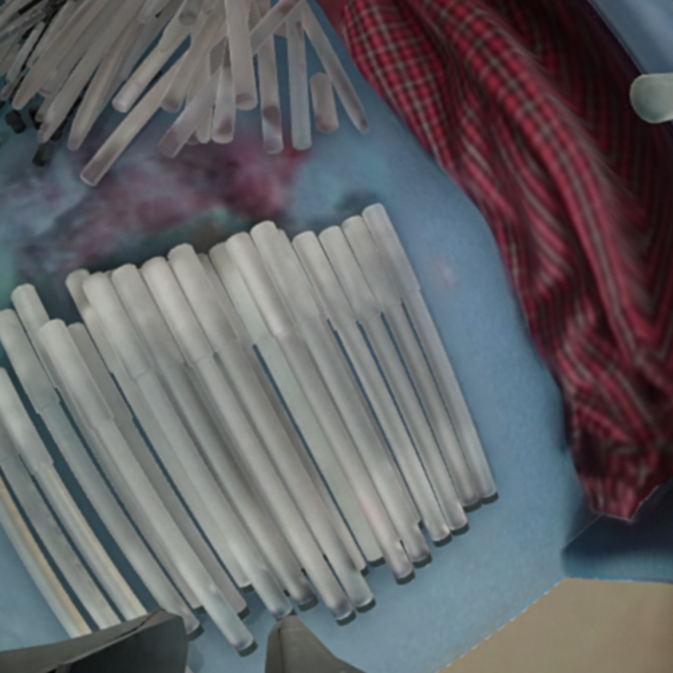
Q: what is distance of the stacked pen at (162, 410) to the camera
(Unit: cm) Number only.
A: 16.6
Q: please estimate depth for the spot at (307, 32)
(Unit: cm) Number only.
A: 23.8
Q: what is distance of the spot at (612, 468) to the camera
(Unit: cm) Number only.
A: 19.9
